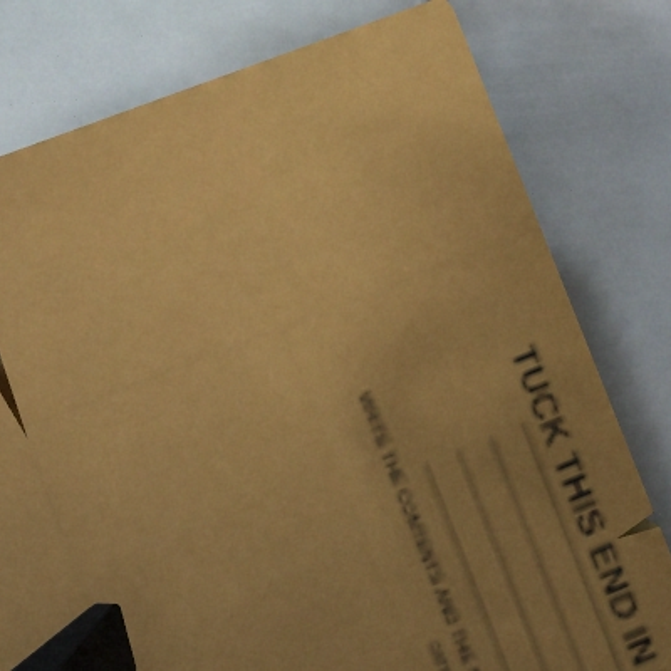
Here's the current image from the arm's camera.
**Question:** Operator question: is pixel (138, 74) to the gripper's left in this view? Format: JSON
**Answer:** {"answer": true}

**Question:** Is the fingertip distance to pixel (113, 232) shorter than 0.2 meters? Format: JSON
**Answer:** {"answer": true}

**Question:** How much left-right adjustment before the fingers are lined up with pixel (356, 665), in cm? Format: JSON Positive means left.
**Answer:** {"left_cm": 1.9}

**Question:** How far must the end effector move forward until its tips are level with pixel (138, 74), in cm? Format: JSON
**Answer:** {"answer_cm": 17.7}

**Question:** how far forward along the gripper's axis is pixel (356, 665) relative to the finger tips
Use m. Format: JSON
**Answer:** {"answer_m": 0.030}

